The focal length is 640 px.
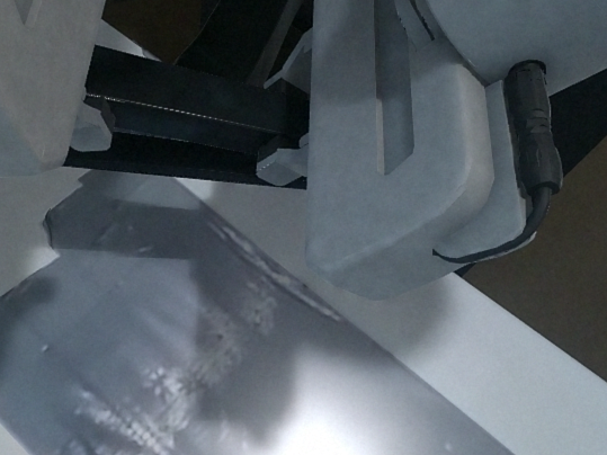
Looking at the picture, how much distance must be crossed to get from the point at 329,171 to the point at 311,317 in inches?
6.84

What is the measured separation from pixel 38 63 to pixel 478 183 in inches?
5.44

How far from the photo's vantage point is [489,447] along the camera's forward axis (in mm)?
392

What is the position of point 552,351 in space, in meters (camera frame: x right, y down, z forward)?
(0.150, 0.076, 0.429)

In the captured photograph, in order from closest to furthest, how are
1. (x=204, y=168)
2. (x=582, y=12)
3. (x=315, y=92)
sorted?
(x=582, y=12)
(x=315, y=92)
(x=204, y=168)

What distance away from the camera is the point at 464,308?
0.431 m

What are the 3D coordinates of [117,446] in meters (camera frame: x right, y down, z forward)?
(-0.103, 0.122, 0.350)

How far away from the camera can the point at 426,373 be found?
0.406 metres

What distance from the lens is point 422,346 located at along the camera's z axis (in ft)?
1.357

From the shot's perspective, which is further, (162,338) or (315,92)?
(162,338)

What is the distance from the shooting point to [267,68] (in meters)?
0.841

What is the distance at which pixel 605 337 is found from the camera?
4.273 ft

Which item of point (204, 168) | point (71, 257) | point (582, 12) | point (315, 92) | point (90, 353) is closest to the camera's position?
point (582, 12)

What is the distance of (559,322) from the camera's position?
51.11 inches

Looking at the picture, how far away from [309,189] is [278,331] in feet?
0.531

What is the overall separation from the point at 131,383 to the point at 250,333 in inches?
3.04

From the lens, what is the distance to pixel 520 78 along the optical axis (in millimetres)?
216

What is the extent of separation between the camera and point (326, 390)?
38.8 centimetres

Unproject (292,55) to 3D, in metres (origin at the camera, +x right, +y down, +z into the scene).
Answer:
(-0.006, -0.086, 0.323)

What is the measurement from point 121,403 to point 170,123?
6.61 inches

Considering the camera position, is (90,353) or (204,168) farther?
(90,353)

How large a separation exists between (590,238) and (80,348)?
4.097ft
